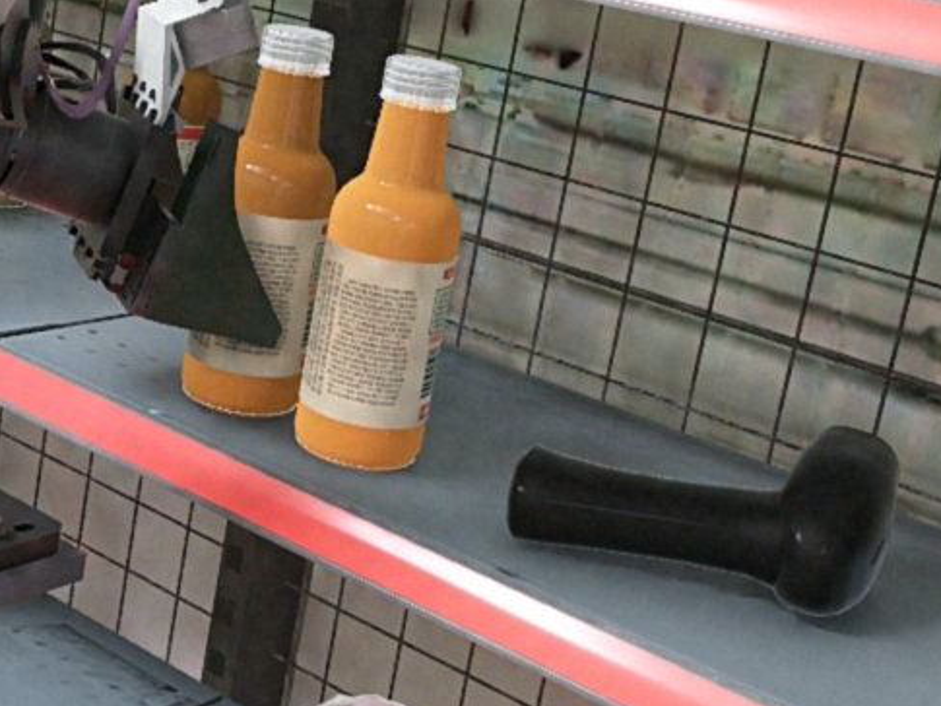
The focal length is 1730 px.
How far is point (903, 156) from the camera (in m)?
0.975
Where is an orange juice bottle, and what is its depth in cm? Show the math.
Pixel: (371, 229)
Endpoints: (350, 467), (420, 95)
Apparent size = sqrt((420 - 350)^2 + (467 - 95)^2) = 379 px
Physical size: about 18.4 cm
Distance from the camera = focal length * physical size / apparent size = 1730 * 18.4 / 379 = 84.0 cm
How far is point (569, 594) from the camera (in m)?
0.744
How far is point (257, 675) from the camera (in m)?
1.265
